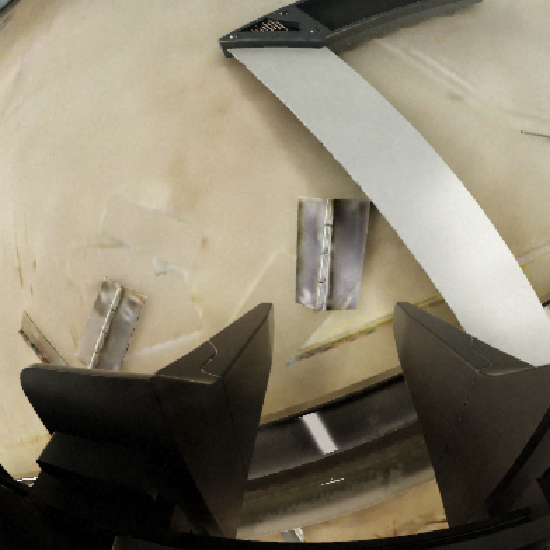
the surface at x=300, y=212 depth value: 14.7cm.
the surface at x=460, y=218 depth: 11.7cm.
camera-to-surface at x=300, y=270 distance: 14.6cm.
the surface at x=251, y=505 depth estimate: 11.4cm.
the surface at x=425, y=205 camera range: 12.0cm.
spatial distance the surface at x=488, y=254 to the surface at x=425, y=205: 3.4cm.
